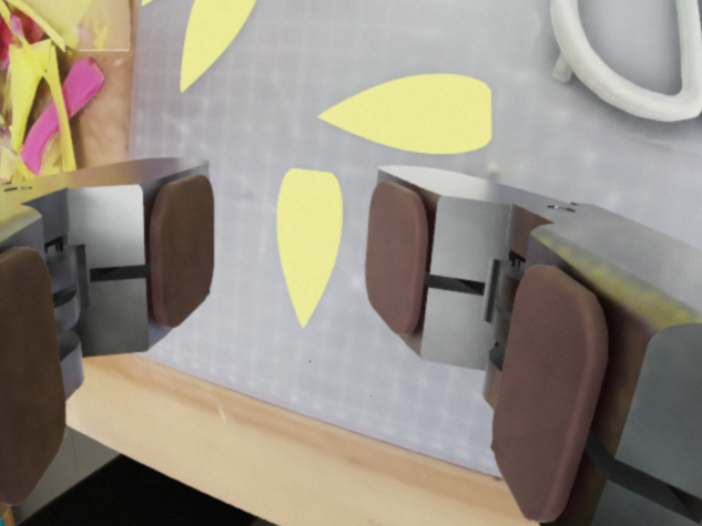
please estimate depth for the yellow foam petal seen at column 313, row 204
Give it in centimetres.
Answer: 20.8 cm
